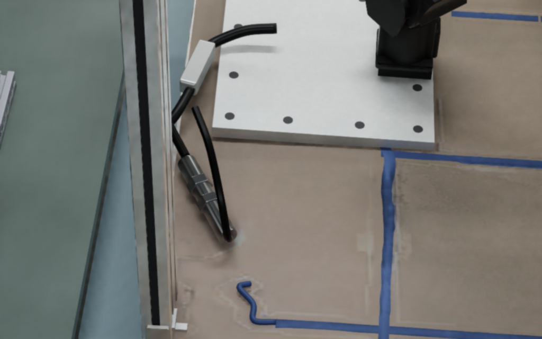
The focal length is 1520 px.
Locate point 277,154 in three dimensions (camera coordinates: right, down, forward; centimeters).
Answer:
(0.7, -1.7, 168.3)

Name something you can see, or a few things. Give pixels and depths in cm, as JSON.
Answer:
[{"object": "black cable", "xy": [196, 109], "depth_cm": 156.8}]

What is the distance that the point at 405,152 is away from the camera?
1689mm

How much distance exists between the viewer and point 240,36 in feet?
5.746

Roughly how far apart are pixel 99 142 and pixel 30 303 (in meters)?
0.286

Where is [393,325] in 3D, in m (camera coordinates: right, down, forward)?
(0.122, 0.156, 1.529)

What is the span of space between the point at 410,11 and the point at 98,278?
2.147ft

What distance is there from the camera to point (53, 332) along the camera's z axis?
6.174ft

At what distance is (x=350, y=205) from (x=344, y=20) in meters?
0.276

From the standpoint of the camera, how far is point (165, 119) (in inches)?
51.45

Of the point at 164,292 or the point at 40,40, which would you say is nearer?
the point at 164,292

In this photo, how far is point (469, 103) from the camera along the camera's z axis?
68.65 inches

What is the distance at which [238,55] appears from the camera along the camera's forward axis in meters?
1.761

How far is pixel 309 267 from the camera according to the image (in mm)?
1577

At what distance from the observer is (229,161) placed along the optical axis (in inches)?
65.90

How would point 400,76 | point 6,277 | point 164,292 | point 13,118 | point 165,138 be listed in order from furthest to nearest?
point 13,118 > point 6,277 > point 400,76 > point 164,292 > point 165,138

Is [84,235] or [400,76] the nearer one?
[400,76]

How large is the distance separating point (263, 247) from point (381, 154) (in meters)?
0.187
